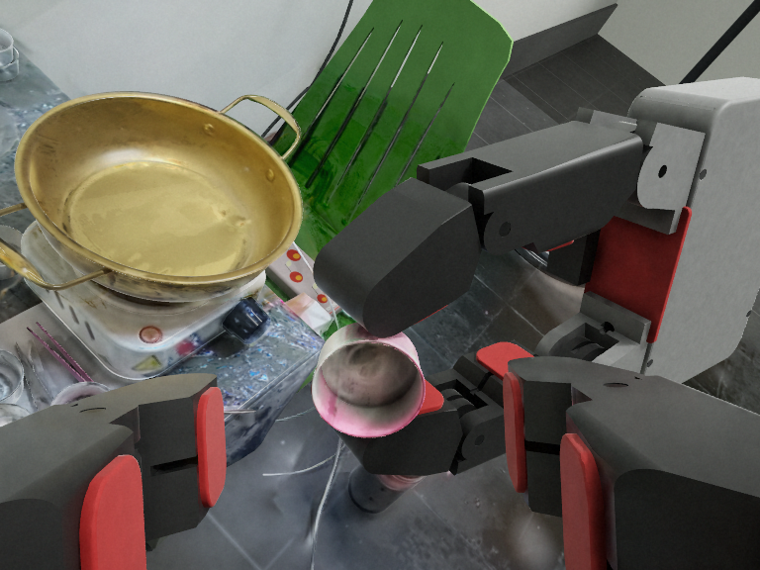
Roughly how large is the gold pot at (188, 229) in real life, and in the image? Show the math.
Physical size: about 18.9 cm
Edges: (19, 192), (301, 200)
Apparent size = sqrt((301 - 19)^2 + (200 - 192)^2) = 282 px
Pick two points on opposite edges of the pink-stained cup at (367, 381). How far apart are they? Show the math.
Physical size: about 4.4 cm
Edges: (314, 371), (425, 393)
Apparent size = sqrt((425 - 314)^2 + (393 - 371)^2) = 113 px
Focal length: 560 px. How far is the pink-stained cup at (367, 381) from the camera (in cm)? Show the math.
Distance from the camera = focal length * physical size / apparent size = 560 * 4.4 / 113 = 21.8 cm
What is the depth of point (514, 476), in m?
0.173
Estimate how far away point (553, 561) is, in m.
1.065
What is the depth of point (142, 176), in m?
0.462
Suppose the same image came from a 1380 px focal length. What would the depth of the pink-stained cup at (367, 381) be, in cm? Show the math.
Distance from the camera = focal length * physical size / apparent size = 1380 * 4.4 / 113 = 53.7 cm
